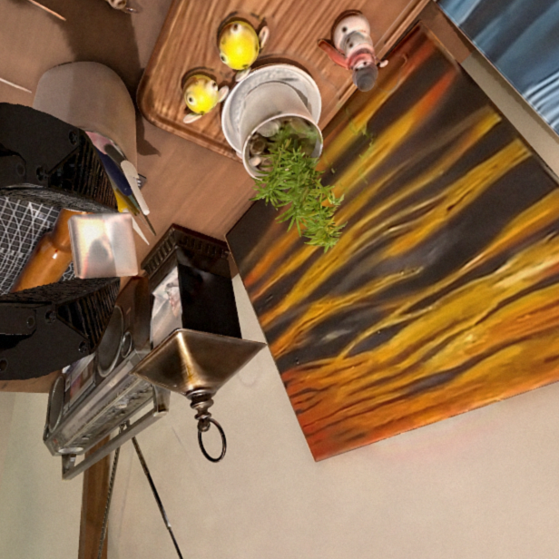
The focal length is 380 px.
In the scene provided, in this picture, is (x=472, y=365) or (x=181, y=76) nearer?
(x=472, y=365)

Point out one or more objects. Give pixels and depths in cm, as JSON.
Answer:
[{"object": "bronze lantern", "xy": [211, 351], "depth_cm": 40.1}, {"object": "potted plant", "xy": [266, 136], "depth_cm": 32.6}, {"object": "small shiny square block", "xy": [90, 234], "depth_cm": 17.5}, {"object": "yellow bird", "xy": [198, 99], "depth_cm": 31.7}, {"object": "grey boombox radio", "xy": [86, 401], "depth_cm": 58.4}, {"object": "small snowman figurine", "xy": [351, 44], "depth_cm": 30.0}]

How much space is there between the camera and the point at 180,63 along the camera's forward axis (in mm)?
317

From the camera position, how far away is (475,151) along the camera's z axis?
0.996ft

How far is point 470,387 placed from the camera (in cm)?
29.8

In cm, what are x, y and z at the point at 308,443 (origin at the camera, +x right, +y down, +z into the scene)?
(3.1, 17.6, 39.9)

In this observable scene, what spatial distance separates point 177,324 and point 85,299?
36.1 cm

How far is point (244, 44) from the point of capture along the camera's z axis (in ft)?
0.953

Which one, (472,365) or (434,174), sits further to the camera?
(434,174)

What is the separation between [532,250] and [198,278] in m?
0.335

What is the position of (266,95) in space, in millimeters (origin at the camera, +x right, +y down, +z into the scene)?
(-12, -156, 326)

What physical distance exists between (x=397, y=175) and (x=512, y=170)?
0.286 ft

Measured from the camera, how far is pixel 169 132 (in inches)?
14.09

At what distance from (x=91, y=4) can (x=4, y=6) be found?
0.196 ft

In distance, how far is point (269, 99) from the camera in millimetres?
321

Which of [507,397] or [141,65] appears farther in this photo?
[141,65]

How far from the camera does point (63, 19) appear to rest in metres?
0.275

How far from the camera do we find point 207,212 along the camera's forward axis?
47.2 centimetres
